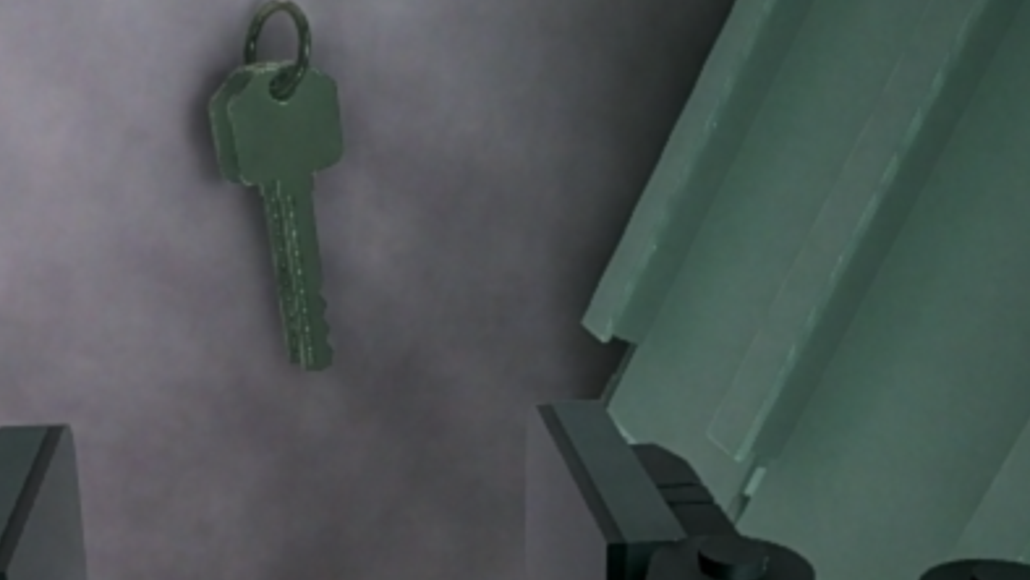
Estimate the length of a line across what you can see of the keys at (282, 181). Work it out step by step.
Real size: about 6.7 cm
Edge pixels: (261, 8), (306, 370)
Size in the image = sqrt((306 - 261)^2 + (370 - 8)^2) = 365 px
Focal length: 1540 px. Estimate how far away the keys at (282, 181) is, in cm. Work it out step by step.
Distance = focal length * real size / size in the image = 1540 * 6.7 / 365 = 28.3 cm
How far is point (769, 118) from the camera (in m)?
0.292
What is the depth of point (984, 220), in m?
0.231
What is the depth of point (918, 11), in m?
0.260
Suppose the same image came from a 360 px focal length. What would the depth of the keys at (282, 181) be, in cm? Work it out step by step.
Distance = focal length * real size / size in the image = 360 * 6.7 / 365 = 6.6 cm
